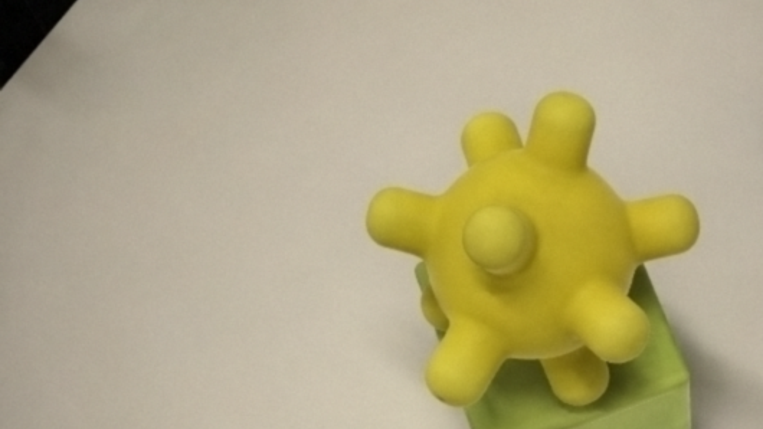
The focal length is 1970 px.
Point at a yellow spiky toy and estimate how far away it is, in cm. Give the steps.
Pixel: (534, 239)
Opposite edges: (448, 188), (626, 361)
Size in pixels = √((626 − 448)² + (361 − 188)²) = 248 px
Real size ≈ 5.7 cm
Distance = focal length × real size / size in pixels = 1970 × 5.7 / 248 = 45.3 cm
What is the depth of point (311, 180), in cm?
56.6
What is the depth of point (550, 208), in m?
0.44
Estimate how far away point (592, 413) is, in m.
0.48
